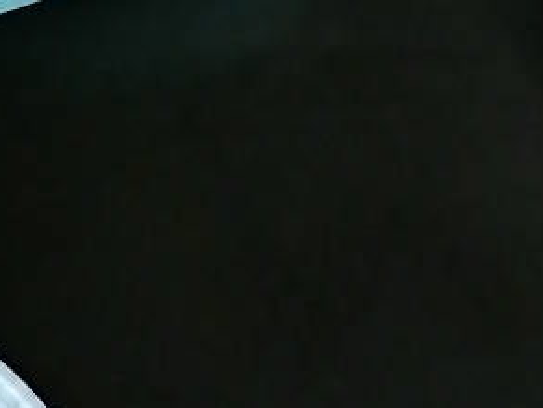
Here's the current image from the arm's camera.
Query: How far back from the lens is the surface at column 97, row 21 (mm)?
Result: 190 mm
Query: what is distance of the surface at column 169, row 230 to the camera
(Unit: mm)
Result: 193 mm
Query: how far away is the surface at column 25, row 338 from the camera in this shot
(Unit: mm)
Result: 199 mm
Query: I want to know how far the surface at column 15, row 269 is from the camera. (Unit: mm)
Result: 198 mm
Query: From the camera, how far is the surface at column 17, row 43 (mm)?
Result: 193 mm
